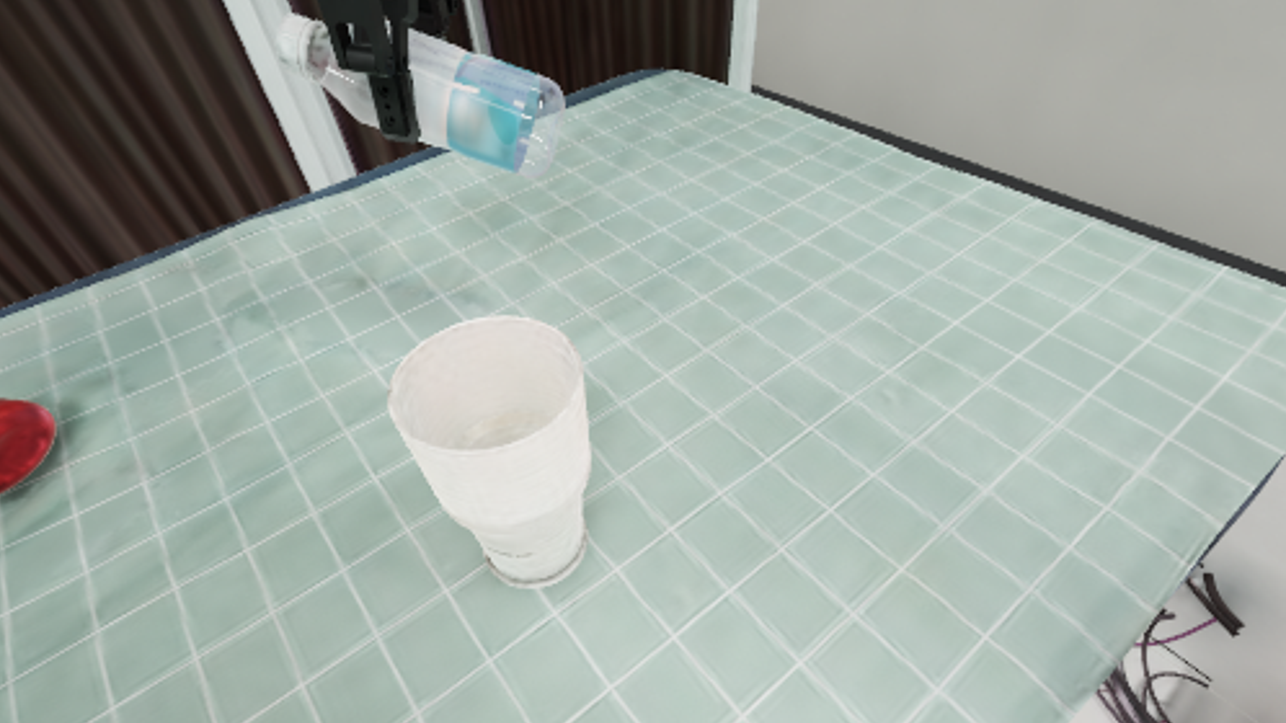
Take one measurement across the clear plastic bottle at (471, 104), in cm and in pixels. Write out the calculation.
Actual size ~ 8.8 cm
Opposite edges: (413, 84), (560, 136)
Apparent size = sqrt((560 - 413)**2 + (136 - 84)**2) = 156 px
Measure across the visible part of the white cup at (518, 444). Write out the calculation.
Actual size ~ 7.2 cm
Opposite edges: (435, 493), (585, 406)
Apparent size = sqrt((585 - 435)**2 + (493 - 406)**2) = 173 px
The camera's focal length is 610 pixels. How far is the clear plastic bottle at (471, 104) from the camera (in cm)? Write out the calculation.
Distance = focal length * actual size / apparent size = 610 * 8.8 / 156 = 34.4 cm
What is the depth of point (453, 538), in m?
0.348
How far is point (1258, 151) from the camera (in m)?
1.413
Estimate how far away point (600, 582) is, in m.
0.326
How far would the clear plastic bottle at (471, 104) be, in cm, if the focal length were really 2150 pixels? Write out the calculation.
Distance = focal length * actual size / apparent size = 2150 * 8.8 / 156 = 121.3 cm
